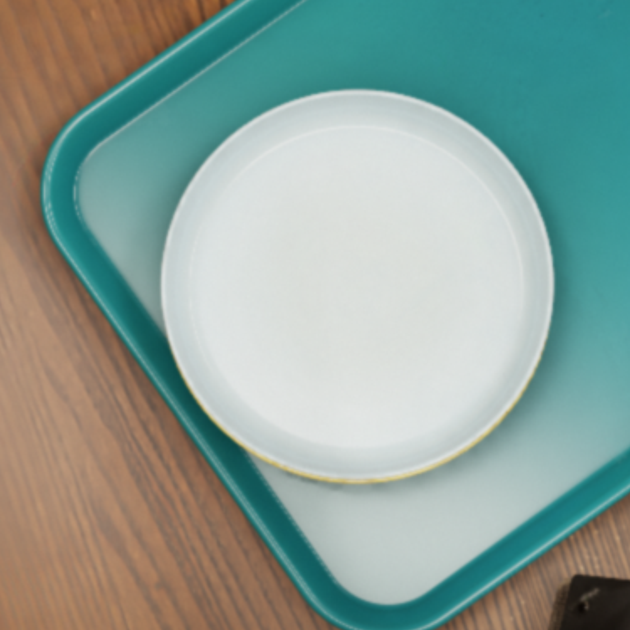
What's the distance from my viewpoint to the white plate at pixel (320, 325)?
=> 1.42 m
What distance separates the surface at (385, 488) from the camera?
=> 1.43 m
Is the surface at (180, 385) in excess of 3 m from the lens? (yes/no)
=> No
